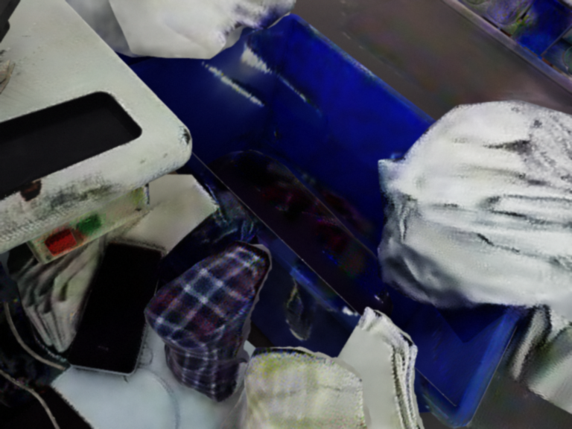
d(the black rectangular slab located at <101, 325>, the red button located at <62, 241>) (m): 0.183
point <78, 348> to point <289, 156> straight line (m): 0.985
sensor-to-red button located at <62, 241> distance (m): 0.335
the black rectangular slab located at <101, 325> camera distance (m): 0.476
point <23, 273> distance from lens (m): 0.450
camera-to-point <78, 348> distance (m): 0.456
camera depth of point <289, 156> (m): 1.338
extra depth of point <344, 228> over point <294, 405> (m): 0.762
